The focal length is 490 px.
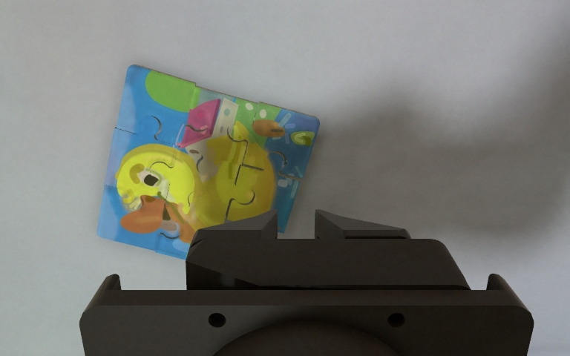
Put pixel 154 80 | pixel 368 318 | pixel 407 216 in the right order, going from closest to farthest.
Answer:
pixel 368 318, pixel 154 80, pixel 407 216

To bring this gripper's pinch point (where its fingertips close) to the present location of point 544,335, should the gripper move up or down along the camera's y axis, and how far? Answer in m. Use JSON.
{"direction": "down", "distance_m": 0.067}

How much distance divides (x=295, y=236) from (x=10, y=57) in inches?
5.98

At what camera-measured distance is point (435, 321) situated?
109mm

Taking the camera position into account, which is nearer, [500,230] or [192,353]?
[192,353]

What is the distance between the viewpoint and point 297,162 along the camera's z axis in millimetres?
227

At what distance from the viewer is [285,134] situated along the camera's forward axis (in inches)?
8.72

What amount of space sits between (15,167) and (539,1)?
24.4 cm

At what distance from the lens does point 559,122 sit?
222 mm

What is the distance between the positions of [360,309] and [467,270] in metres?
0.165

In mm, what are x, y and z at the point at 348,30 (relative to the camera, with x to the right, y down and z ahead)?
(27, -63, 206)

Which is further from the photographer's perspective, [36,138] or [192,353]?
[36,138]

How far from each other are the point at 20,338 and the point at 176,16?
196 mm

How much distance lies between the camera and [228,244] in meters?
0.130

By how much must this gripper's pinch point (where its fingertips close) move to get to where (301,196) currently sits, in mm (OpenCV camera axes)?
(3, -11, 22)

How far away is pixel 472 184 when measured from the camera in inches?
9.21

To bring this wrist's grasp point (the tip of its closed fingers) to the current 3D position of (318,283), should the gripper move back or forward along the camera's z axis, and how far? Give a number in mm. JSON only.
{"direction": "back", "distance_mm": 95}

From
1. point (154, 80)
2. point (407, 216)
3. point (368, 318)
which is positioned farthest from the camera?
point (407, 216)

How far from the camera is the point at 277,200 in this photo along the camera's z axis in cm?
23.4

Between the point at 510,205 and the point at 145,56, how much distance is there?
18.5 centimetres

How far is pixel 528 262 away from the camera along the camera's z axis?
0.823 feet

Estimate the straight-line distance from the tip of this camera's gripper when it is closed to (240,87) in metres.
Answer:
0.065

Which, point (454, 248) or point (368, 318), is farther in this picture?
point (454, 248)

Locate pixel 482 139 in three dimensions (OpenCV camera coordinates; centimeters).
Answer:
(9.1, -1.8, 22.5)

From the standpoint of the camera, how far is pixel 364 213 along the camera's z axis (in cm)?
24.0

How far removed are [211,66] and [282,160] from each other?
0.053m

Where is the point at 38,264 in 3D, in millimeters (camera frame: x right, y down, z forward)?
(-127, 44, 250)
